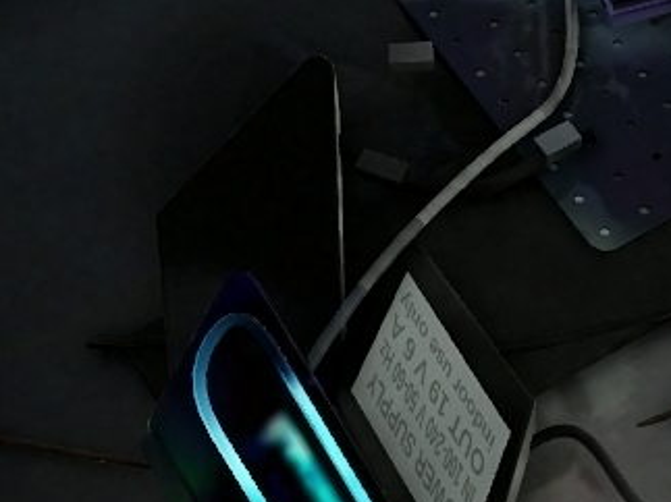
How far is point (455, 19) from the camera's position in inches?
52.80

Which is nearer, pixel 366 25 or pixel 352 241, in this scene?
pixel 352 241

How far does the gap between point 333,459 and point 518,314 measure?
0.547 feet

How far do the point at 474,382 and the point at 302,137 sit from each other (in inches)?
6.87

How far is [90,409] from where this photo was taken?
1.236m

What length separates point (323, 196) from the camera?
1.243 m

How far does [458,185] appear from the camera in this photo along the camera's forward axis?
4.098 ft

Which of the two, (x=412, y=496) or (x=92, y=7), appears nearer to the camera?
(x=412, y=496)

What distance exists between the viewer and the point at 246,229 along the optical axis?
4.053 ft

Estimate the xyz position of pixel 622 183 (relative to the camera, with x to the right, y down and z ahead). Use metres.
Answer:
(0.157, -0.037, 1.273)

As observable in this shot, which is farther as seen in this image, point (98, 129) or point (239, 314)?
point (98, 129)

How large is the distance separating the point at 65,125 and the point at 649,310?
35.3cm

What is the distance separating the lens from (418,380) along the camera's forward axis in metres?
1.189

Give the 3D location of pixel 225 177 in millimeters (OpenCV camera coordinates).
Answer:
(-59, -40, 1254)

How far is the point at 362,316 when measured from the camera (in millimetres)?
1243

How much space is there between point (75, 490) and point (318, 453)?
6.12 inches

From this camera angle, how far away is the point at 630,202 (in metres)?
1.266
